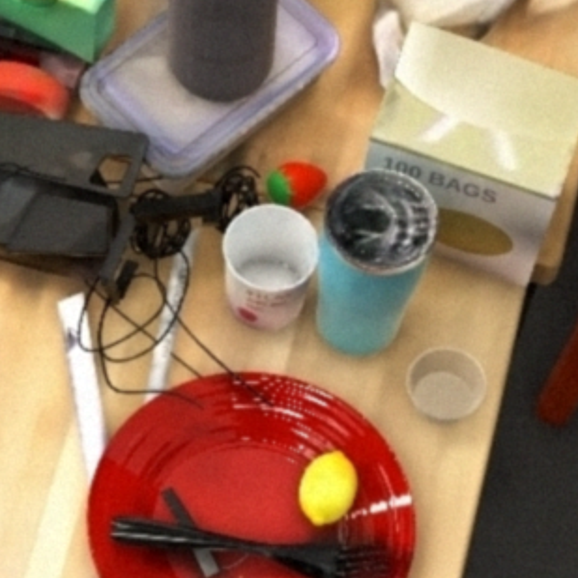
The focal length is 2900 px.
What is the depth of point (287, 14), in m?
2.44
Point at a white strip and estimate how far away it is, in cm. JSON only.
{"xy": [94, 438], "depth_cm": 232.4}
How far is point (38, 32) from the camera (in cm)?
242.2
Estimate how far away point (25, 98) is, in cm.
241.0
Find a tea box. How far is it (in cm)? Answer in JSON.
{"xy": [504, 174], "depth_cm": 228.2}
